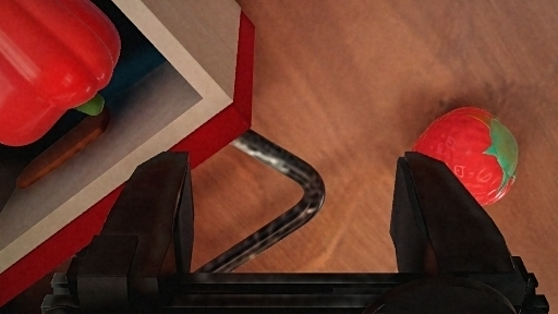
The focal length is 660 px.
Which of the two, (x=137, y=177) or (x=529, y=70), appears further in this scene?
(x=529, y=70)

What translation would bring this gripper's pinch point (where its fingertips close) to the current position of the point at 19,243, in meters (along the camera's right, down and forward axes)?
(-0.082, 0.018, 0.028)

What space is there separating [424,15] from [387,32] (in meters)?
0.015

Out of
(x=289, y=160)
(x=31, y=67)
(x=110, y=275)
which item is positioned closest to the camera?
(x=110, y=275)

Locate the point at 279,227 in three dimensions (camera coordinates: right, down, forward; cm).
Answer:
(0.0, 2.6, 24.9)

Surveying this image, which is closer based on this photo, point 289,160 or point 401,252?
point 401,252

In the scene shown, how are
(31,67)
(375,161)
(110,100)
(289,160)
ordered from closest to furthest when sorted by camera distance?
(31,67), (289,160), (110,100), (375,161)

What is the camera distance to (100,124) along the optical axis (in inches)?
8.72

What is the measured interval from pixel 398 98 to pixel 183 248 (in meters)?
0.148

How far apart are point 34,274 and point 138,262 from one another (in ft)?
0.306

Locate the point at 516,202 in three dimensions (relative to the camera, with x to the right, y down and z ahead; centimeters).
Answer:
(10.8, 2.1, 30.0)

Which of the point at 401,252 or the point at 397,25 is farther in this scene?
the point at 397,25

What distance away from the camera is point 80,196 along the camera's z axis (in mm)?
192

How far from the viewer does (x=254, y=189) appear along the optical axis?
11.54 inches

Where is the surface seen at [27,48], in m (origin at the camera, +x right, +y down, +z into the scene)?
(-0.064, -0.028, 0.169)

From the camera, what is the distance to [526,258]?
12.46 inches

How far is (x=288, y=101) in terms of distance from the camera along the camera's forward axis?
27.2cm

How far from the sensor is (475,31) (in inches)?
10.21

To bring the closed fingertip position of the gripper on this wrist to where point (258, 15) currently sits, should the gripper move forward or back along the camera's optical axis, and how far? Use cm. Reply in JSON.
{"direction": "forward", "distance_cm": 8.3}

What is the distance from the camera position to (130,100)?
23.3cm

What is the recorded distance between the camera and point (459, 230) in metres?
0.135

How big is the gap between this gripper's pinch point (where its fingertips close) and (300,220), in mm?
77

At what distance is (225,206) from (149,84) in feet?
0.275

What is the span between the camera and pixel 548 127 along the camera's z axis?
0.923 ft

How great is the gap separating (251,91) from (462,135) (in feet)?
0.298

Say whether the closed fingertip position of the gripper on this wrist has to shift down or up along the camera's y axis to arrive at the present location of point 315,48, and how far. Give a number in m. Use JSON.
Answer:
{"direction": "up", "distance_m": 0.050}
